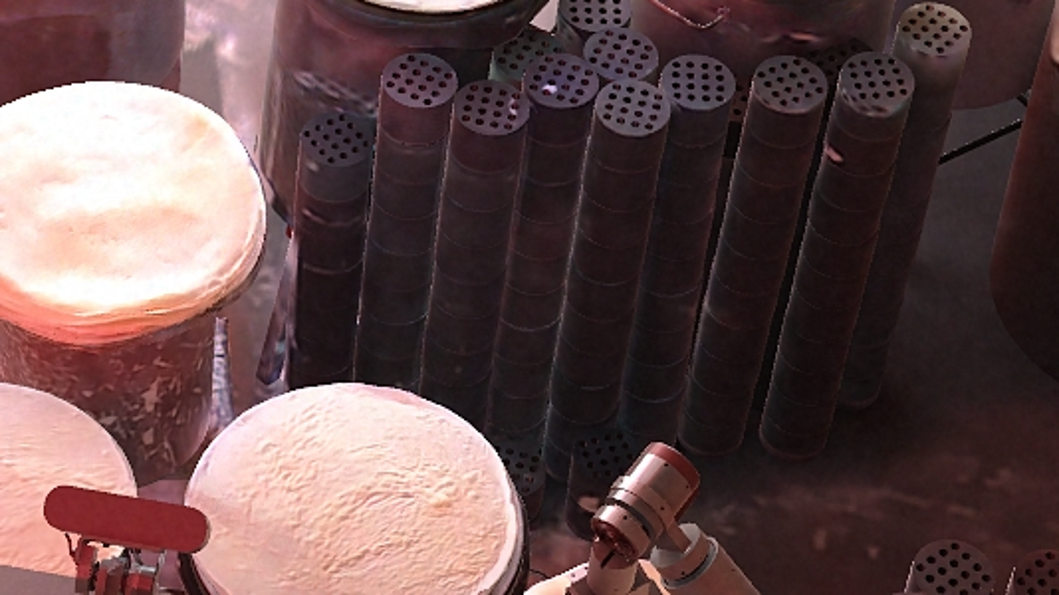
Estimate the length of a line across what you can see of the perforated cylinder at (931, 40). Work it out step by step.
Physical size ≈ 12.5 cm
Endpoints: (918, 93), (941, 4)
Size in pixels = √((941 - 918)² + (93 - 4)²) = 92 px
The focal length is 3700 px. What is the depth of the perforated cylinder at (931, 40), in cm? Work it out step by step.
Depth = focal length × physical size / size in pixels = 3700 × 12.5 / 92 = 502.7 cm
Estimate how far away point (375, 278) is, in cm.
508.7
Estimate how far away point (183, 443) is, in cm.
469.1
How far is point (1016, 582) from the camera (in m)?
4.40
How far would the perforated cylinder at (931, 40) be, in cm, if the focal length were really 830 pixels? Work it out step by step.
Depth = focal length × physical size / size in pixels = 830 × 12.5 / 92 = 112.8 cm
